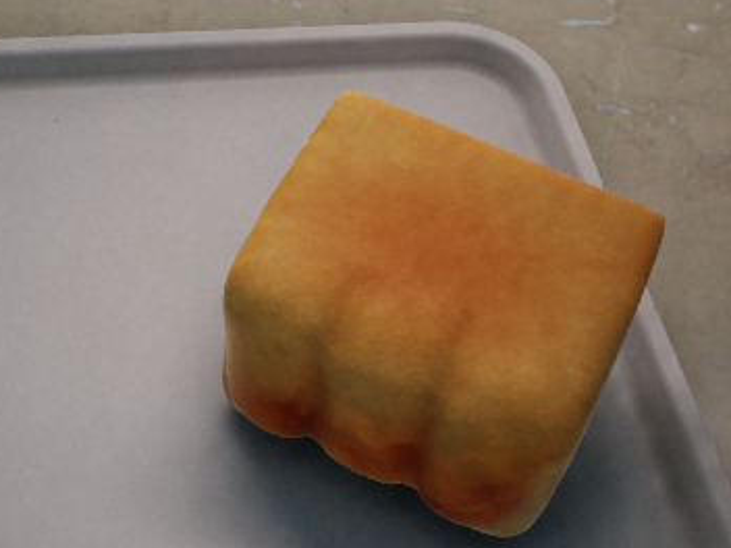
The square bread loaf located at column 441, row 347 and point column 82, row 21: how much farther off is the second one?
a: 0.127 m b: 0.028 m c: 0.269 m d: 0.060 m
a
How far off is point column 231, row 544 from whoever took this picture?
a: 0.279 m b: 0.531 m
a
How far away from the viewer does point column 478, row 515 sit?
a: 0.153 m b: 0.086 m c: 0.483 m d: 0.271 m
d
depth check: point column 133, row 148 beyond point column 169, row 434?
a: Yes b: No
a
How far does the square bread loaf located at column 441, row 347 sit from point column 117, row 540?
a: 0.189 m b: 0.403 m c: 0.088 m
c
